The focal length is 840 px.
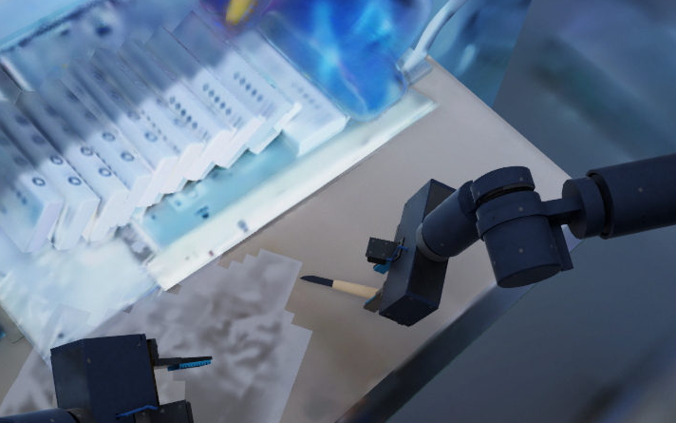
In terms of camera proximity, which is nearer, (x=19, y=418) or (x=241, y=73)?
(x=19, y=418)

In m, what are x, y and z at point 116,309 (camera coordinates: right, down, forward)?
(-0.286, 0.126, 1.086)

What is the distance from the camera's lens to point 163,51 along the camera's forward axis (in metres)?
1.231

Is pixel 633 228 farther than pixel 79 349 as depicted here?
Yes

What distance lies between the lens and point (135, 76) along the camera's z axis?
1.190m

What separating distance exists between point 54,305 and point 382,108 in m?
0.537

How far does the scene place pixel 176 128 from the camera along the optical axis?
1132 millimetres

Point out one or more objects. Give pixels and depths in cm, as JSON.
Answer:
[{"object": "small knife", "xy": [341, 284], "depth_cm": 112.5}, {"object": "shallow pale carton", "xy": [23, 288], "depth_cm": 109.4}]

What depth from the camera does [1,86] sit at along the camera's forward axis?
4.130 ft

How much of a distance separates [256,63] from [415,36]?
0.258 metres

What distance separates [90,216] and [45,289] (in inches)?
4.38

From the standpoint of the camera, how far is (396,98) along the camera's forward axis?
1.265m

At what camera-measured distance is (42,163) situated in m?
1.107

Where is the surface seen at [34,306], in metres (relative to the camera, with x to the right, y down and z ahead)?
(-0.390, 0.122, 1.082)

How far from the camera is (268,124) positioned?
1201 mm

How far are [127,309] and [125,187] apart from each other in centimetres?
15.9

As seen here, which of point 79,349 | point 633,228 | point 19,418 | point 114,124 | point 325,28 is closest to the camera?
point 19,418

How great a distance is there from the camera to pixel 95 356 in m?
0.713
